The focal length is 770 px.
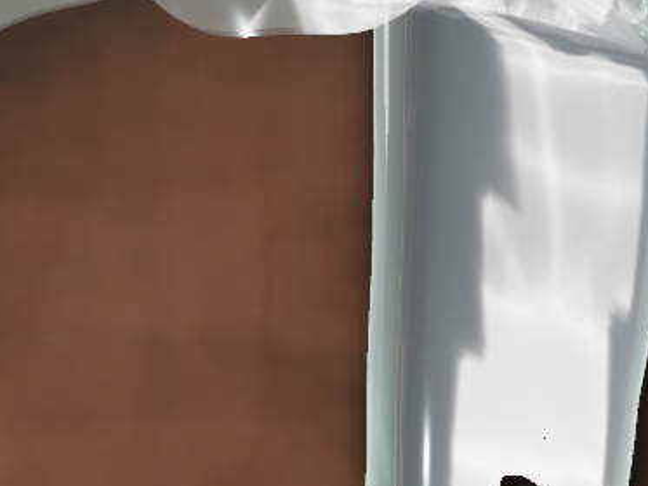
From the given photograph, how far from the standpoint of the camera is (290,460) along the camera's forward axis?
18.9 centimetres

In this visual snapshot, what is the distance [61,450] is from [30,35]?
0.091m

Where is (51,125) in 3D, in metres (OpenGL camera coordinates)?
(-0.052, 0.022, -0.139)

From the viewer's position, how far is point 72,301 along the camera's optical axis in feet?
0.510

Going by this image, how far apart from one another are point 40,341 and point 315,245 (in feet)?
0.199

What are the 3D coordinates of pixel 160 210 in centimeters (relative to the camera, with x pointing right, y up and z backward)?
(-3.3, 0.7, -15.3)

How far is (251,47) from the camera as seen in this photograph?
0.475 ft

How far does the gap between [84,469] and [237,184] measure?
0.074m

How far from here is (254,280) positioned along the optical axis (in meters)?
0.166

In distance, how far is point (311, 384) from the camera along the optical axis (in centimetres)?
18.2

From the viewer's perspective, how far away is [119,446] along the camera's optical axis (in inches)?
6.82

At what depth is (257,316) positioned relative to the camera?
0.558 feet

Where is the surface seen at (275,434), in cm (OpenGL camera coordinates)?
(-1.2, -4.4, -18.5)

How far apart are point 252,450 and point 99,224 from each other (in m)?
0.068

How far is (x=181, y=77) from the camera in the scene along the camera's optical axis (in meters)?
0.143

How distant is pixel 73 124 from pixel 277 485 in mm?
101

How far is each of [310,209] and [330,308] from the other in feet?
0.081

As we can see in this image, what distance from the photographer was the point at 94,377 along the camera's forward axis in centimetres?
16.4
